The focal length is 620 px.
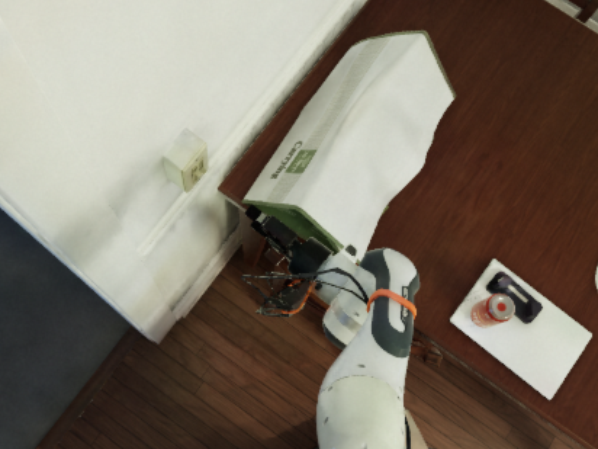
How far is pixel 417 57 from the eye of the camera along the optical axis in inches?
59.32

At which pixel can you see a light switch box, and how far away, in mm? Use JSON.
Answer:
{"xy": [177, 156], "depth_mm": 1112}

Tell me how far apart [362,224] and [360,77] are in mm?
353

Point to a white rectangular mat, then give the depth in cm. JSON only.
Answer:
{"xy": [555, 350], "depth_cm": 150.4}

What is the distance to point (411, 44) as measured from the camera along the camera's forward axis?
1493 mm

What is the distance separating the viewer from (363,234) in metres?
1.49

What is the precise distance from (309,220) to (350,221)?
135 mm

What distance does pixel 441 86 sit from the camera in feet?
5.22

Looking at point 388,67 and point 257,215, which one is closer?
point 257,215

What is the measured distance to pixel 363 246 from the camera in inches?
58.39

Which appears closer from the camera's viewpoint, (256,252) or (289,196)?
(289,196)

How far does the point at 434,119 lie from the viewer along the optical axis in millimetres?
1596

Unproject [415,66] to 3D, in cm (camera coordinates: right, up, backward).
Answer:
(27.5, 37.2, -151.2)

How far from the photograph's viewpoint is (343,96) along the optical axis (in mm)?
1530

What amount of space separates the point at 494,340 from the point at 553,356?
0.15 metres

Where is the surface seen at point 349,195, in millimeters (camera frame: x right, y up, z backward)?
(117, 67, -1465)

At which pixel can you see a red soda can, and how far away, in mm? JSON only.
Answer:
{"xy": [482, 310], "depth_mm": 1422}

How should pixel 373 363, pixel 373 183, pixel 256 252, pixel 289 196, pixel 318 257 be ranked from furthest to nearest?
pixel 256 252
pixel 373 183
pixel 289 196
pixel 318 257
pixel 373 363

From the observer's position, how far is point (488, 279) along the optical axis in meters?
1.54

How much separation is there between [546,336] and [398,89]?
27.22 inches
